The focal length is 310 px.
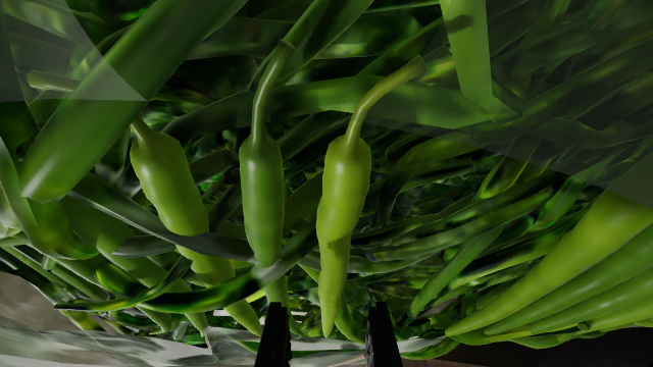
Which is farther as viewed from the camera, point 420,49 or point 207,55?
point 207,55

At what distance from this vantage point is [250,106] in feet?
0.279

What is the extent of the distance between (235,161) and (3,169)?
6.5 centimetres

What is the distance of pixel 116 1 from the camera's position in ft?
0.299

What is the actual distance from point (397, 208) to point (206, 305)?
111 mm

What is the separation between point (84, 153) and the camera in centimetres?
7.0

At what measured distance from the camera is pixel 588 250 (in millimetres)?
116

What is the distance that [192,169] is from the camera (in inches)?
4.58

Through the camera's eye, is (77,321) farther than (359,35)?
Yes

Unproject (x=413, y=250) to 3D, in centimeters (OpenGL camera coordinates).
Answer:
(3.8, -2.9, -13.5)

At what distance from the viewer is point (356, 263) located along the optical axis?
0.142 meters

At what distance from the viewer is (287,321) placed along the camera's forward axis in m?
0.101

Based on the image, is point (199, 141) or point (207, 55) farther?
point (199, 141)

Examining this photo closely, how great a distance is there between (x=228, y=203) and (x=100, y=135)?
0.150ft

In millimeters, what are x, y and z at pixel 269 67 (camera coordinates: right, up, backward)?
(-12, 24, -63)

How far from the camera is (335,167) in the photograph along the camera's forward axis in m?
0.081

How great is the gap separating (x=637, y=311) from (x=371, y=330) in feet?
0.640
